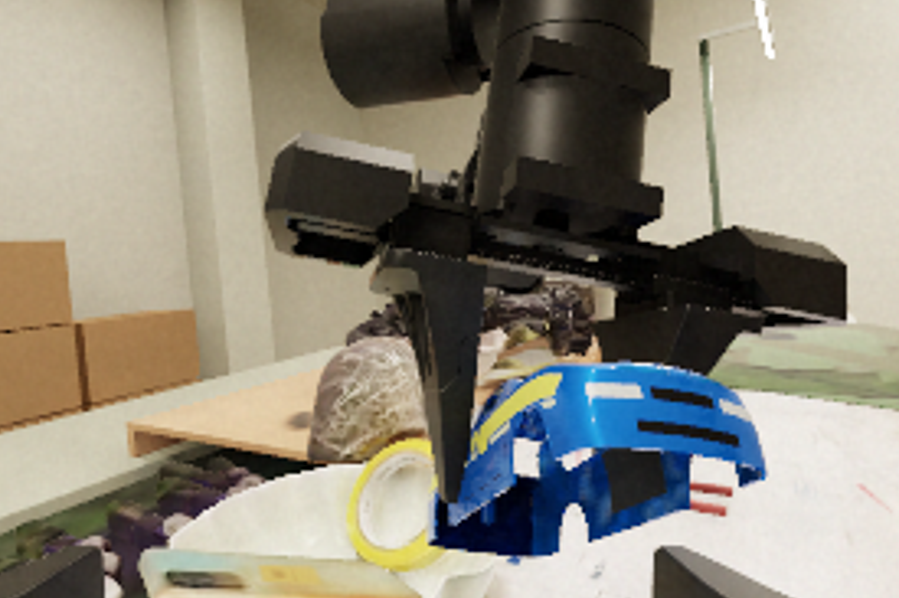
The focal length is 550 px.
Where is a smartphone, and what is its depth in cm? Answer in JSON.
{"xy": [302, 583], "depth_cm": 32.1}
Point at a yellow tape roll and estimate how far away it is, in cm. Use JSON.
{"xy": [423, 557], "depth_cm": 39.6}
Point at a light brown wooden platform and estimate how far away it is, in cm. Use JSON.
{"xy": [279, 426], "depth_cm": 66.8}
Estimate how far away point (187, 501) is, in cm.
58.0
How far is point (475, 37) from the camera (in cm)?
21.8
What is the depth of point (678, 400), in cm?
11.0
